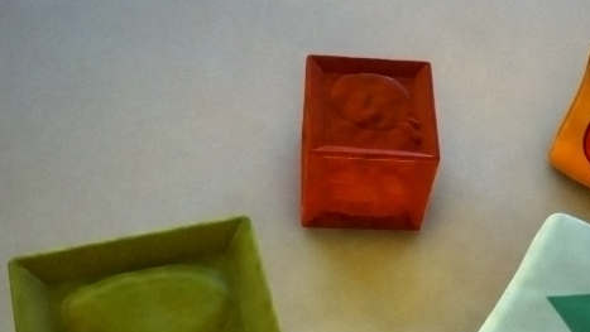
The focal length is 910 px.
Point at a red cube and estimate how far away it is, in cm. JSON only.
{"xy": [382, 150], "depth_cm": 36.5}
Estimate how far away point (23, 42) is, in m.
0.436
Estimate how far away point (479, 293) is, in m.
0.396
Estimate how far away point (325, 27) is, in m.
0.464
